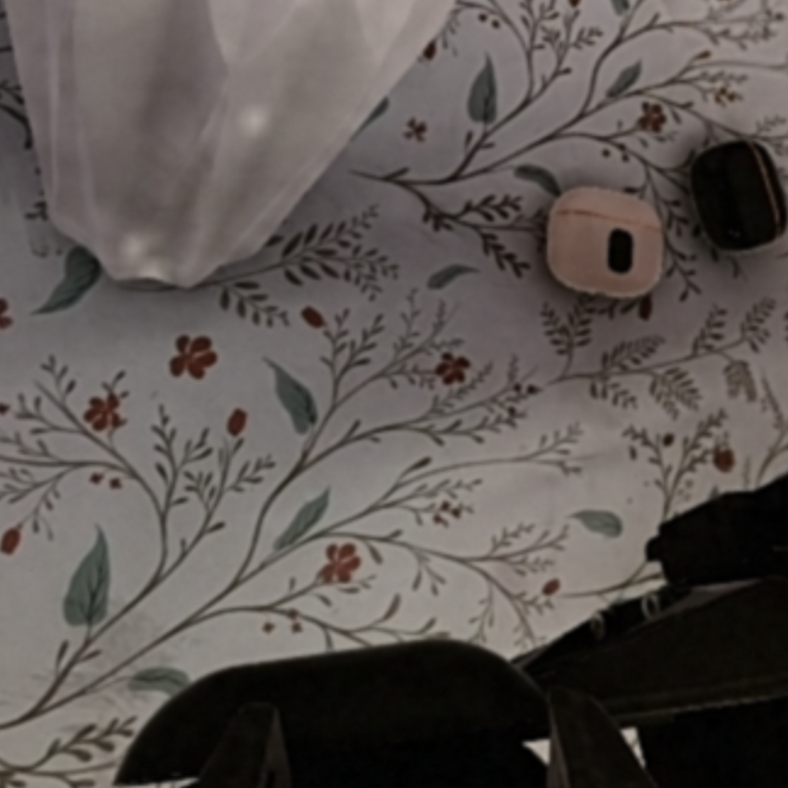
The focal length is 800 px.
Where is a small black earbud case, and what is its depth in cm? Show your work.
Location: (755, 198)
Endpoints: (722, 141), (754, 250)
Span in pixels = sqrt((754 - 722)^2 + (250 - 141)^2) = 114 px
Real span ≈ 5.3 cm
Depth = focal length * real span / span in pixels = 800 * 5.3 / 114 = 37.2 cm
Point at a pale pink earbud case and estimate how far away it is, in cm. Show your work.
Location: (589, 222)
Endpoints: (547, 241), (661, 241)
Span in pixels = 661 - 547 = 114 px
Real span ≈ 5.2 cm
Depth = focal length * real span / span in pixels = 800 * 5.2 / 114 = 36.5 cm
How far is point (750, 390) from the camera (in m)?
0.387
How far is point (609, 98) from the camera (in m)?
0.382
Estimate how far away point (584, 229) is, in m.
0.340
